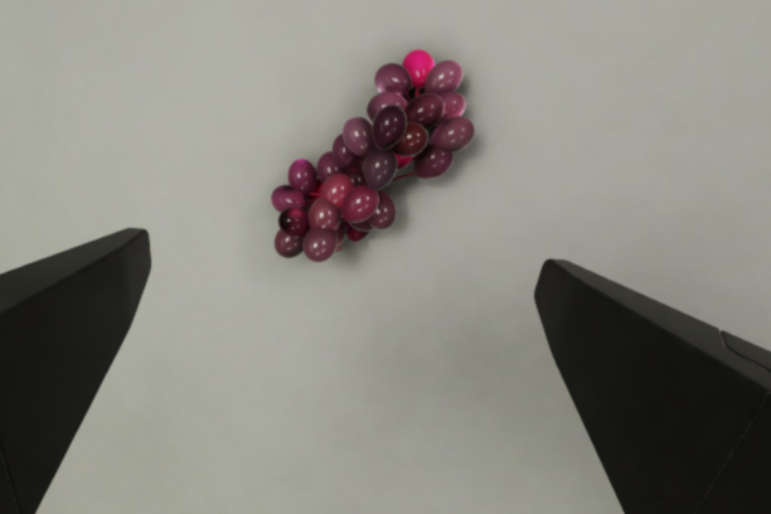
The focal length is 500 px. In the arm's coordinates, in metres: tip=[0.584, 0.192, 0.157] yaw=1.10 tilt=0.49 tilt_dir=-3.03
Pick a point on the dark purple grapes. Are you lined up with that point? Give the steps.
Dark purple grapes: pixel (315, 222)
Where the gripper would land: (415, 235)
Offset right in the image ≈ -0.048 m
Offset up in the image ≈ 0.005 m
Image right, in the arm's axes = (cos(yaw), sin(yaw)) = (cos(1.10), sin(1.10)) = (0.454, 0.891)
Image up, in the arm's axes = (-sin(yaw), cos(yaw)) = (-0.891, 0.454)
Move = offset right * image right + offset up * image up = -0.048 * (0.454, 0.891) + 0.005 * (-0.891, 0.454) = (-0.026, -0.040) m
Target = tip + move = (0.584, 0.192) + (-0.026, -0.040) = (0.558, 0.152) m
Distance to move = sqrt((-0.026)^2 + (-0.040)^2) = 0.048 m
Lined up (within 0.02 m)? 0.048 >= 0.02, so no
